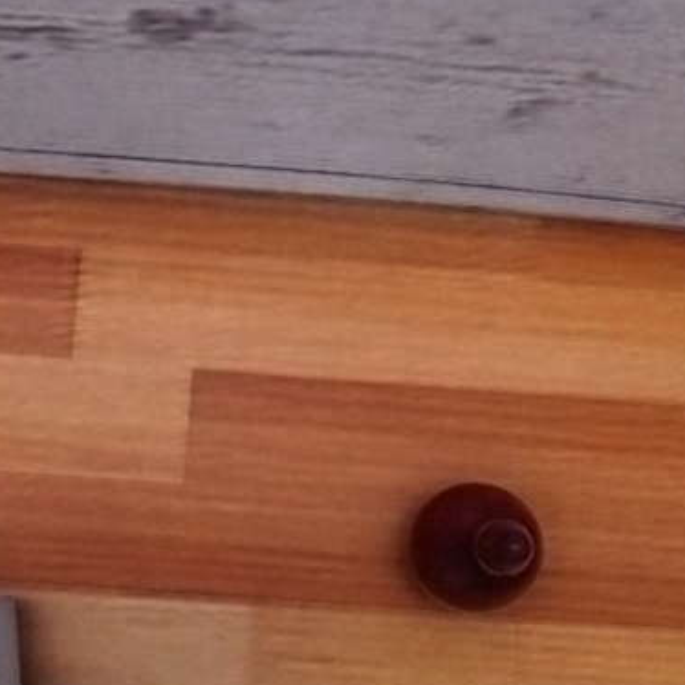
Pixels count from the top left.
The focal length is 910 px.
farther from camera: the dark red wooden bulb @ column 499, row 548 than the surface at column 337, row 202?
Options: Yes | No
No
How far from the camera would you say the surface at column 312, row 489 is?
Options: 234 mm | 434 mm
234 mm
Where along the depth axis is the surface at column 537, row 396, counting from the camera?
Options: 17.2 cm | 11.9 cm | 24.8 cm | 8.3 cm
24.8 cm
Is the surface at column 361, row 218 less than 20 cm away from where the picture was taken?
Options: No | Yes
No
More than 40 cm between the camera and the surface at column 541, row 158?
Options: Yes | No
No
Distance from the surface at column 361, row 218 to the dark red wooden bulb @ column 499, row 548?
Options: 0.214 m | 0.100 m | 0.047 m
0.100 m
